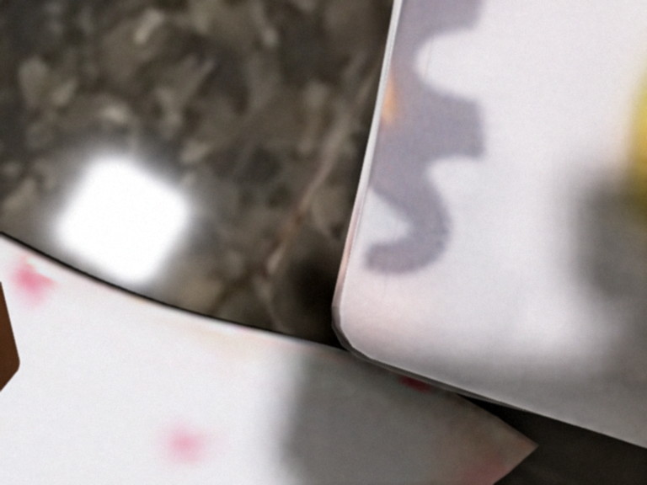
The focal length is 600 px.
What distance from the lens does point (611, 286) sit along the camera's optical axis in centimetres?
10.7

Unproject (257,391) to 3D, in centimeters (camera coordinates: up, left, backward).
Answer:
(-3.5, 1.5, -14.1)

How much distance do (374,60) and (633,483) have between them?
0.12 m

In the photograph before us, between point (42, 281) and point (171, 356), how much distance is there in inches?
1.39

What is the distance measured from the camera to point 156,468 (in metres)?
0.14

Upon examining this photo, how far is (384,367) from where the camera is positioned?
140 mm

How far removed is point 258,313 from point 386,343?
4.2 cm

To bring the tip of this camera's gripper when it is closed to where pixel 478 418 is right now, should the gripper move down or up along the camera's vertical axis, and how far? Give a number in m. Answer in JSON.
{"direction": "down", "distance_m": 0.030}

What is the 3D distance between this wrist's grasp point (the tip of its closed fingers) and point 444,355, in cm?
5.0

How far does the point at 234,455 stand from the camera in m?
0.14

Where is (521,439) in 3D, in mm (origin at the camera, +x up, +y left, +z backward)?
(-45, -45, -139)

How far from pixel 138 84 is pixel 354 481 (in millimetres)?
106

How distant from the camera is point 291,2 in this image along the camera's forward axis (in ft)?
0.47

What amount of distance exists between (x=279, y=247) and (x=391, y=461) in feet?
0.18

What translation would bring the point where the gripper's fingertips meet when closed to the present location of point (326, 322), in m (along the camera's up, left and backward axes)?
(-0.009, 0.000, -0.076)

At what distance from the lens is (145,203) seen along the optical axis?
0.14 metres

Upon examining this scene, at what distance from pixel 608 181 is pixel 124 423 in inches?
4.59

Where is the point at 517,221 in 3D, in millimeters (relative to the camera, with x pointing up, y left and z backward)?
(4, -35, -108)

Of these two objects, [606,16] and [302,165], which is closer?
[606,16]

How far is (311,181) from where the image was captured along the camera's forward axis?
143 mm

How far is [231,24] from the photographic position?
14.3cm

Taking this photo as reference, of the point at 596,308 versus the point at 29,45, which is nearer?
the point at 596,308

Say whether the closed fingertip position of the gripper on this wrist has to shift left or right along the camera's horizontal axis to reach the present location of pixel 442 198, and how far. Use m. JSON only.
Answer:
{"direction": "right", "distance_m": 0.021}

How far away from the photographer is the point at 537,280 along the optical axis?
0.355 ft

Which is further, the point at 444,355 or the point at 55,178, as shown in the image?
the point at 55,178
